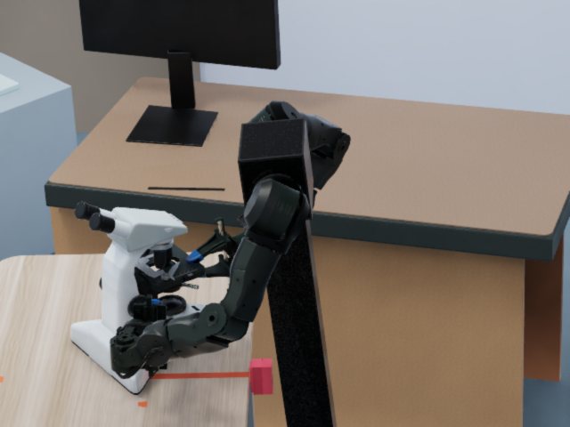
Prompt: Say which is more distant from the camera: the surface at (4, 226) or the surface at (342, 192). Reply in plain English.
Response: The surface at (4, 226) is more distant.

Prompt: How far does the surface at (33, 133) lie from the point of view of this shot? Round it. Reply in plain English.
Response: The surface at (33, 133) sits about 575 cm away.

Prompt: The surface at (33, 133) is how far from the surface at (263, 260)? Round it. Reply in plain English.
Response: The distance is about 230 cm.

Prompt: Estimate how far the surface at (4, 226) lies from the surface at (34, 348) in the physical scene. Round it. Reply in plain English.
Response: Best guess: 175 cm.

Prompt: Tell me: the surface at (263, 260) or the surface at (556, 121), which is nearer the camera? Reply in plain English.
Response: The surface at (263, 260), by the look of it.

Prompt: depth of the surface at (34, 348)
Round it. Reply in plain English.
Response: Roughly 408 cm.

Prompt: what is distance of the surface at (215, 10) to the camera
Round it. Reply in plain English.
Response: 491 cm from the camera.

